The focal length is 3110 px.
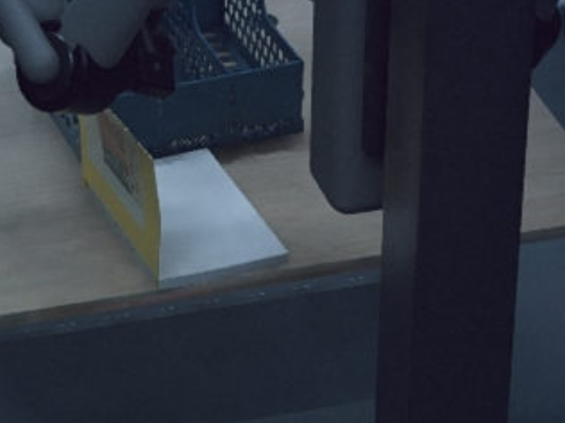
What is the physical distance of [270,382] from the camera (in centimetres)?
369.4

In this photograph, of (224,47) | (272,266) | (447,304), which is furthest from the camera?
(224,47)

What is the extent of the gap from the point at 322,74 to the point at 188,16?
560 millimetres

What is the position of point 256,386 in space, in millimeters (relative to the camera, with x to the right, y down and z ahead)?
(-31, 208, 3690)

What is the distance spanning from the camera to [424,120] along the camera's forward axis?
9.047ft

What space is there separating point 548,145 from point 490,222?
0.588m

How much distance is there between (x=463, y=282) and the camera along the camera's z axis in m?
2.863

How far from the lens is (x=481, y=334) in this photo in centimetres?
290.2

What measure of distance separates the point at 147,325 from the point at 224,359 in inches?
4.49

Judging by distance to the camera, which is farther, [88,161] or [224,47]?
[224,47]

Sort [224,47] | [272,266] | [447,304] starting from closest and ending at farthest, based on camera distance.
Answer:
[447,304] → [272,266] → [224,47]

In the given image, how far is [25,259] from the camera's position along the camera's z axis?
3200mm

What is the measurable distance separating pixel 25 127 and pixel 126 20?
56.2cm

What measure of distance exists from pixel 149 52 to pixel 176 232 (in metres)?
0.220

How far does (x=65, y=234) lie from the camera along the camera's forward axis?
3241 millimetres

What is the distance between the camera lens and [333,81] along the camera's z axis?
2.887m

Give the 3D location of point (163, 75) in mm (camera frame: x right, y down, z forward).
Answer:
(-118, -135, 3098)

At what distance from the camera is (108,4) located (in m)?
2.878

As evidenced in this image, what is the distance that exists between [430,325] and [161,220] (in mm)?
460

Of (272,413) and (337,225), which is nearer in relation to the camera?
(337,225)

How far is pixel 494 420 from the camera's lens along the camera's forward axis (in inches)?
116.57

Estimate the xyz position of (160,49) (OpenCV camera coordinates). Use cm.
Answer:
(-12.4, -16.5, 316.4)

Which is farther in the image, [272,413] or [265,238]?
[272,413]
